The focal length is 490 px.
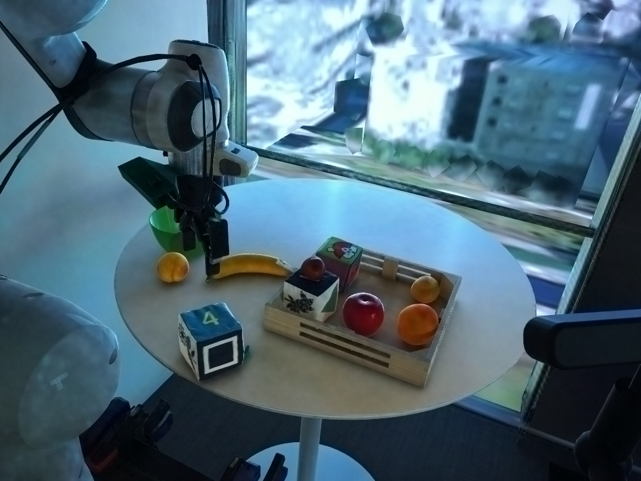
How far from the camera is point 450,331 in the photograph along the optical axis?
92.3cm

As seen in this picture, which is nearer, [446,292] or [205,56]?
[205,56]

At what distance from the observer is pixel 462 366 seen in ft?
2.767

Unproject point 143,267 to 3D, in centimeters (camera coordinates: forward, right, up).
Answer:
(103.2, -37.5, -5.8)

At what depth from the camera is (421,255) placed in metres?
1.160

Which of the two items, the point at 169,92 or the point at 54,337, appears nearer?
the point at 54,337

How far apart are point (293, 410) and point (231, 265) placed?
0.370 m

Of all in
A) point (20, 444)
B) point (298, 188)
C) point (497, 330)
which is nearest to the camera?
point (20, 444)

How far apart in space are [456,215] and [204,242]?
0.834 m

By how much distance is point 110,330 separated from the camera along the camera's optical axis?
1.241 ft

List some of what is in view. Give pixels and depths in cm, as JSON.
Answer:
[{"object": "red apple", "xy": [370, 313], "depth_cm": 84.1}, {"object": "block", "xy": [201, 349], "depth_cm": 73.6}, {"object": "small round fruit", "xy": [426, 288], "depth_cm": 97.0}, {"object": "yellow orange fruit", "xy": [173, 263], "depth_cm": 96.5}]

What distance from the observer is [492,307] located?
100.1cm

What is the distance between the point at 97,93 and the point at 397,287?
2.219ft

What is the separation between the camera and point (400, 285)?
3.399 feet

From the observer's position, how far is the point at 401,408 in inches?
29.70

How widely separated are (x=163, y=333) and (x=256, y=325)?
16.5 cm

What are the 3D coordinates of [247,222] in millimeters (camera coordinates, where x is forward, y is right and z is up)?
(1243, -186, 47)

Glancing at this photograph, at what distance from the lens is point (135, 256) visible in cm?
106.7
